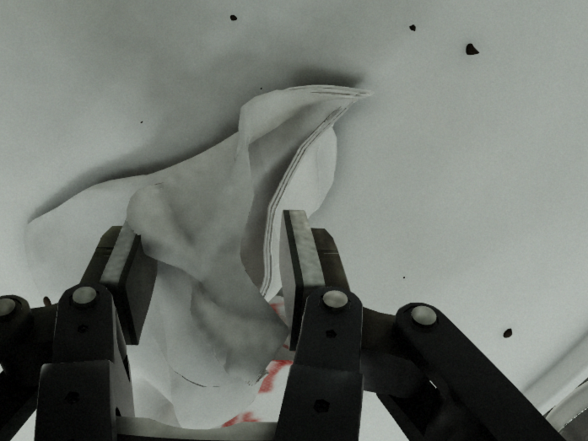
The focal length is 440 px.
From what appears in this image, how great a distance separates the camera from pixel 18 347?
3.03 inches

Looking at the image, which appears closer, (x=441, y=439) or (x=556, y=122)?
(x=441, y=439)

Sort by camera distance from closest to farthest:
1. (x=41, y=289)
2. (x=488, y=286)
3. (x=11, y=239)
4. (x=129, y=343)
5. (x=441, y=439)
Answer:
(x=441, y=439) → (x=129, y=343) → (x=41, y=289) → (x=11, y=239) → (x=488, y=286)

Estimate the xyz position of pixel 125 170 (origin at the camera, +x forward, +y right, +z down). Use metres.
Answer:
(0.173, -0.070, -0.020)

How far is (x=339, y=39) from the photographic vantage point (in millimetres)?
155

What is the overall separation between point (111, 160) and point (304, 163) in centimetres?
8.0

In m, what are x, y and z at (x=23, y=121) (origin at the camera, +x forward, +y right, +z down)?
(0.156, -0.113, -0.040)

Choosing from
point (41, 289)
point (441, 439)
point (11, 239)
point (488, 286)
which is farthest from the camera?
point (488, 286)

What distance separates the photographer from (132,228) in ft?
0.37

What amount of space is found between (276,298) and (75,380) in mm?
151

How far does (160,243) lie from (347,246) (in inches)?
4.35

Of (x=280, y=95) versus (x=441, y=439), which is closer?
(x=441, y=439)

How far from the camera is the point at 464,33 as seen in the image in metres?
0.16

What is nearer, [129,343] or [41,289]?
[129,343]

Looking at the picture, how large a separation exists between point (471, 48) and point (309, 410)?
0.500ft

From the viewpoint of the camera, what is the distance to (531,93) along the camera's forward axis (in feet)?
0.57

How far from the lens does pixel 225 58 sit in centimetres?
15.4

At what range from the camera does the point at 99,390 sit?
61 mm

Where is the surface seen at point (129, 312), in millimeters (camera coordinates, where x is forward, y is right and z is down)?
(98, -39, 22)

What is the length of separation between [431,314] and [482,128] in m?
0.12

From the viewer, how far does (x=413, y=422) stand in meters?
0.09

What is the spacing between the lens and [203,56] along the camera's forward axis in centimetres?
15.3

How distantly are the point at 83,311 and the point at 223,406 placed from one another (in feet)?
0.16
